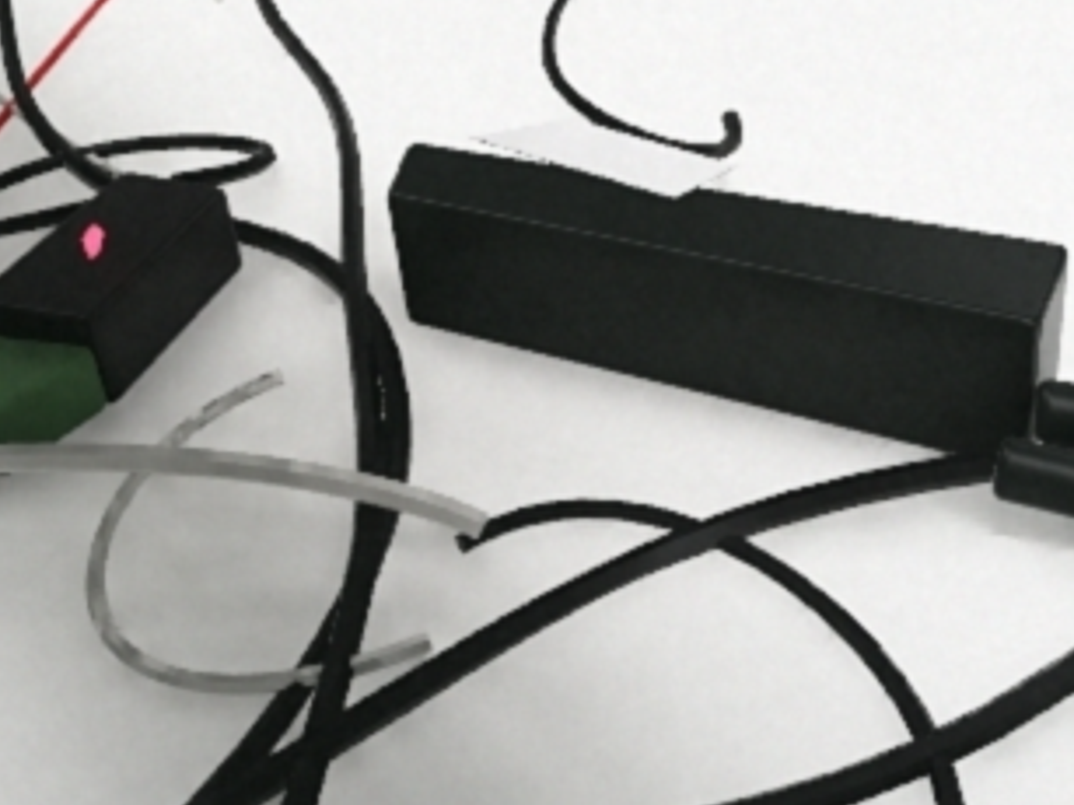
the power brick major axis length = 123 millimetres.
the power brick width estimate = 36 millimetres.
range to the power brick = 276 millimetres.
